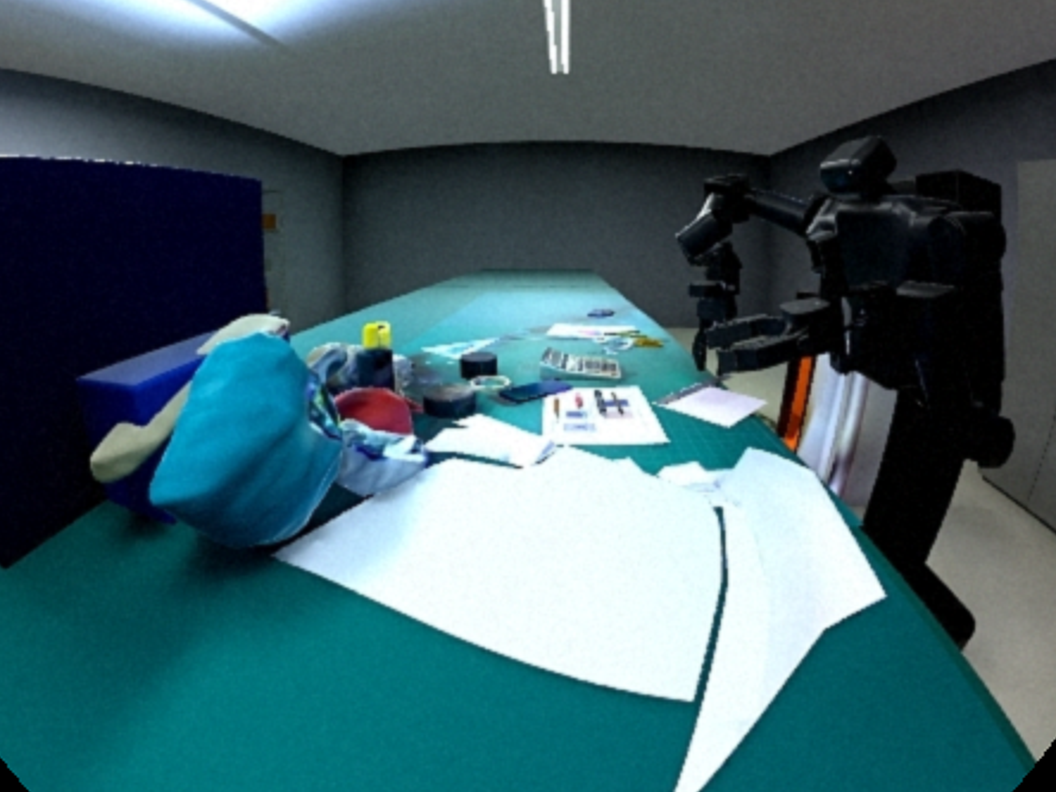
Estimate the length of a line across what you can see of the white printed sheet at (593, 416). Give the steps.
Actual size ≈ 21.4 cm
Edge pixels: (542, 416), (656, 416)
Size in pixels = 656 − 542 = 114 px
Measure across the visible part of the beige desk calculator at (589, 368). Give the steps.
Actual size ≈ 19.5 cm
Edge pixels: (540, 362), (620, 372)
Size in pixels = √((620 − 540)² + (372 − 362)²) = 81 px
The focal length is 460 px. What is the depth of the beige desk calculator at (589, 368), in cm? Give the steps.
Distance from the camera = focal length × actual size ÷ size in pixels = 460 × 19.5 ÷ 81 = 110.7 cm
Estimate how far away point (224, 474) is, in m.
0.356
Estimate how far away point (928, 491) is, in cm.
69.8
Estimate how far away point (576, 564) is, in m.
0.432
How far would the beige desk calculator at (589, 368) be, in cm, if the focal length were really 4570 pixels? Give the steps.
Distance from the camera = focal length × actual size ÷ size in pixels = 4570 × 19.5 ÷ 81 = 1100.2 cm
